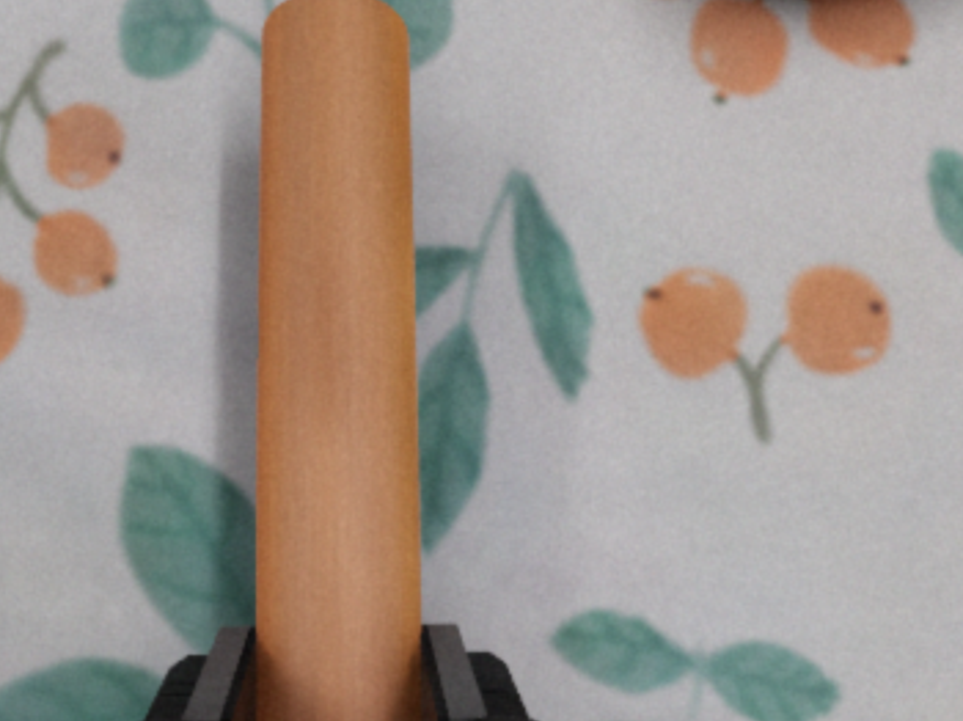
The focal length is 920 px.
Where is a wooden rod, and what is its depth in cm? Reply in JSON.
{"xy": [317, 94], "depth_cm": 15.2}
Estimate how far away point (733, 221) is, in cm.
19.2
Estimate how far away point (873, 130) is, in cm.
19.4
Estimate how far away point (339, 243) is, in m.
0.148
